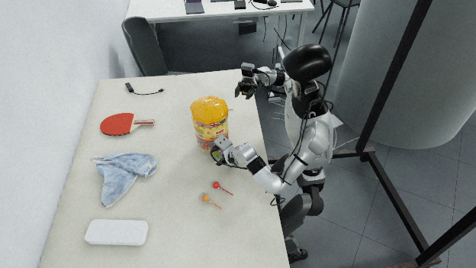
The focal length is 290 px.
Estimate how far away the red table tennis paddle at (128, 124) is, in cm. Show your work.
Real size ≈ 25.3 cm
Edges: (100, 124), (153, 124)
Size in the image = 153 - 100 = 53 px
Distance from the camera = focal length · real size / size in the image = 290 · 25.3 / 53 = 138.4 cm
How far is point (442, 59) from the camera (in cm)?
177.9
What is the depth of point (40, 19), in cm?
111.2
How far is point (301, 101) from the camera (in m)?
0.937
